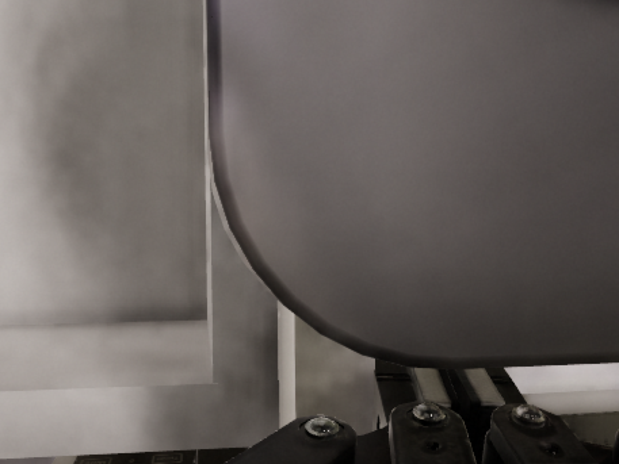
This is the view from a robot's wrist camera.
**The surface at 604,294 to the surface at 421,91, how far? Measure in cm. Just the number.**
2.6

**What distance is there between the surface at 458,25 and the surface at 514,213? Measure in cm. Just the number.**
1.8

**I'd like the distance from the camera to the surface at 169,218. Measure in cm. Just the number.**
28.7

